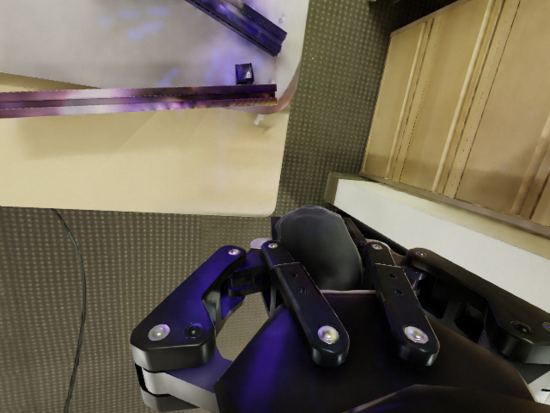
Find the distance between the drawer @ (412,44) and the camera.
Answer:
approximately 40.3 inches
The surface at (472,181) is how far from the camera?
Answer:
approximately 30.5 inches
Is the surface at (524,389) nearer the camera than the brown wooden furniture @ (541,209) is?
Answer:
yes
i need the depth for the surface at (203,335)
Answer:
approximately 2.8 inches
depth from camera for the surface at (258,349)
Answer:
approximately 2.8 inches
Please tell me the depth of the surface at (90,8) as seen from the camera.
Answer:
approximately 10.9 inches
